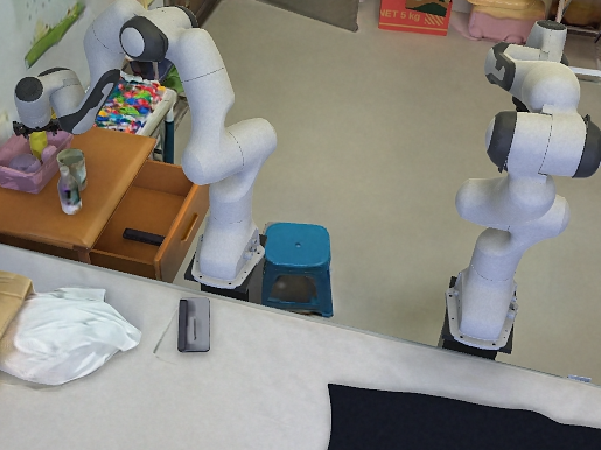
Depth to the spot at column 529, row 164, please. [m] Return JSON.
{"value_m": 1.46}
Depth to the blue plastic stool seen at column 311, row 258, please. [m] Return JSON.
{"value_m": 2.50}
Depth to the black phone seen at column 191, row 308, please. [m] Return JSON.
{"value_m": 1.94}
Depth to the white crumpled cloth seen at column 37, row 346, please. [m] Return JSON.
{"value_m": 1.77}
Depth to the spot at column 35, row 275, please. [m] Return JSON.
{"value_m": 2.01}
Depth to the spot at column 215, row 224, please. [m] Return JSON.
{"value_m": 2.00}
